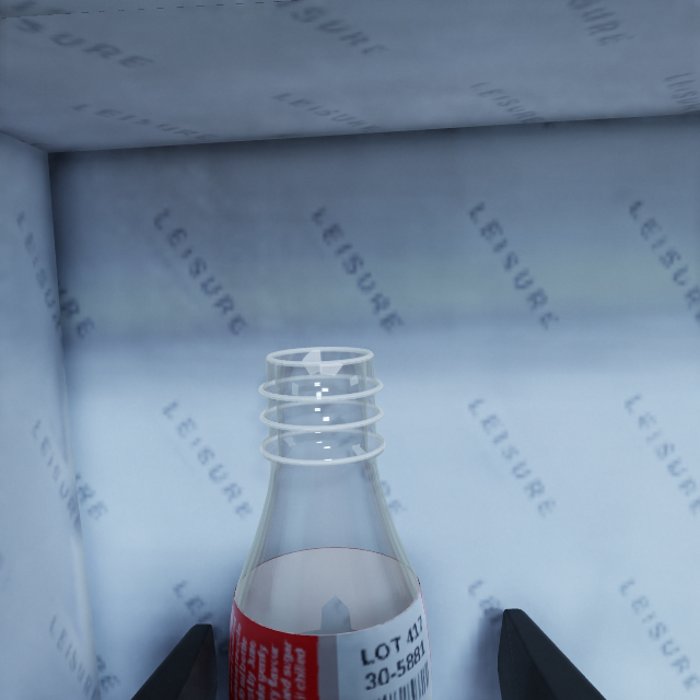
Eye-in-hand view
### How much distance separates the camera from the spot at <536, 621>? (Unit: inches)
Maybe 5.0 in.

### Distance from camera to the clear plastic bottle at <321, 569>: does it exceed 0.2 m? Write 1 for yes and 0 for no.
0

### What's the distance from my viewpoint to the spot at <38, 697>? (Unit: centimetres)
Close to 11.1 cm.

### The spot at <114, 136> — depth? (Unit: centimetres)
11.0 cm.

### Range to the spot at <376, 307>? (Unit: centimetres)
I'd say 12.1 cm.

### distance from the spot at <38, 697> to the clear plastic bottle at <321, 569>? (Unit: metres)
They're about 0.053 m apart.

